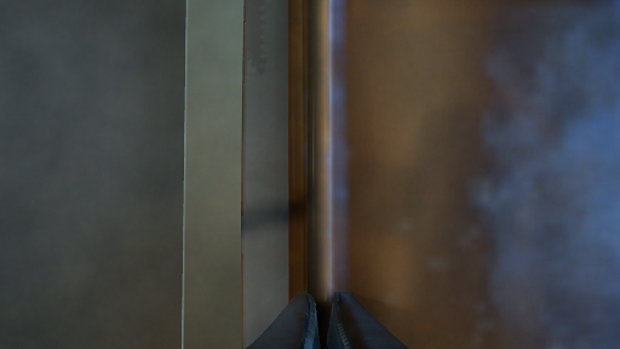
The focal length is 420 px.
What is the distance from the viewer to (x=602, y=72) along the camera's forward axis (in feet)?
0.335

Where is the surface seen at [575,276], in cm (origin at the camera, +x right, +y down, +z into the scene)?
(6.3, 2.4, 9.9)

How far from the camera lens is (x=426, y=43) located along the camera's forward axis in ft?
0.338

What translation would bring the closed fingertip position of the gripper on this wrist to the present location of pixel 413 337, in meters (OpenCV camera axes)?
(0.022, 0.005, 0.002)

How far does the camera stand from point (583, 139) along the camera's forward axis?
101 mm

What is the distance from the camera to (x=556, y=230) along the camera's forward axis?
9.9cm

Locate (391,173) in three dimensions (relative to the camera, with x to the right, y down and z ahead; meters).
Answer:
(0.020, 0.000, 0.101)

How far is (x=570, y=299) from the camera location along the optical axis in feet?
0.322

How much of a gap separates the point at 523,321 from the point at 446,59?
2.55 inches

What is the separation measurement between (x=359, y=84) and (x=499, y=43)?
0.119 feet

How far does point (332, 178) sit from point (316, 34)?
0.110ft

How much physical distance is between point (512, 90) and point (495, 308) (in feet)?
0.172

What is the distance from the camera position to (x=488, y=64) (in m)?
0.103

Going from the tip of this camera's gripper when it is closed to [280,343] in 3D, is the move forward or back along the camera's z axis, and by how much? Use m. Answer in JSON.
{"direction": "back", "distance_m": 0.034}

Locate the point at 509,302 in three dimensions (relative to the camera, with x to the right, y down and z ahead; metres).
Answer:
(0.047, 0.030, 0.098)

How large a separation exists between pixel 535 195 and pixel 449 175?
2.1 cm

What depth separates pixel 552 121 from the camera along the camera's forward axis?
101 millimetres

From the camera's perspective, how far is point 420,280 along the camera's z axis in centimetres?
9.9

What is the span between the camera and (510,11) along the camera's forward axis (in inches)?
4.08

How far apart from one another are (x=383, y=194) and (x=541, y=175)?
38 mm

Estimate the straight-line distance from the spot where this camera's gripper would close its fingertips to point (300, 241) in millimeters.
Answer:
24
